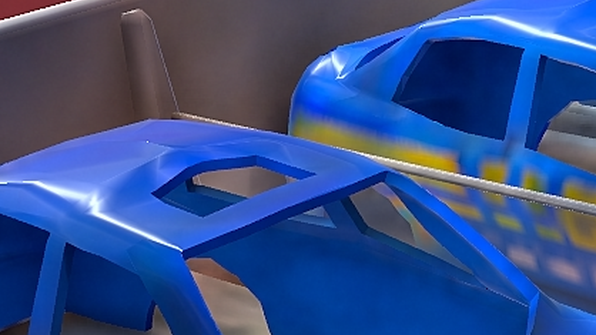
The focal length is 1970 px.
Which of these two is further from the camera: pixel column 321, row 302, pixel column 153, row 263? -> pixel column 321, row 302
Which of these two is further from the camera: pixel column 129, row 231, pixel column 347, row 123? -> pixel column 347, row 123
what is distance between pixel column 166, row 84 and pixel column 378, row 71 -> roughly 33 millimeters
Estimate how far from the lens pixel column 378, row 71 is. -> roughly 289 millimeters
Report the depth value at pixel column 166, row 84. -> roughly 299 millimeters
